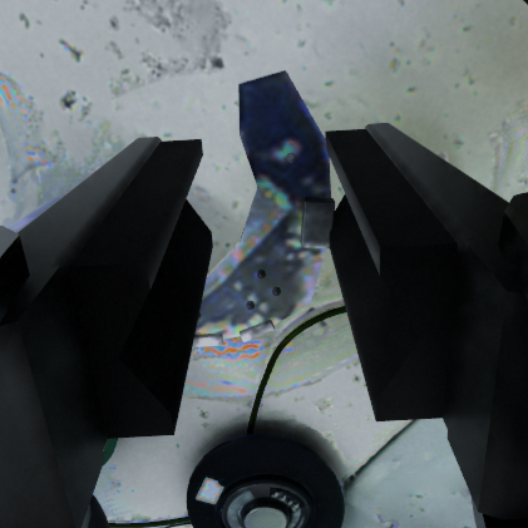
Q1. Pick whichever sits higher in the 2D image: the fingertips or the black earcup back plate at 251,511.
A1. The fingertips are higher in the 2D image.

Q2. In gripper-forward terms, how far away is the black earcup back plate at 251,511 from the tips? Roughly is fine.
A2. About 8 cm, forward only.

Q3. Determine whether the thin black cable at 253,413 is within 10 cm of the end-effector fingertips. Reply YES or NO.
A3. NO

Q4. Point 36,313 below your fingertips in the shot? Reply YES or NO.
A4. YES.

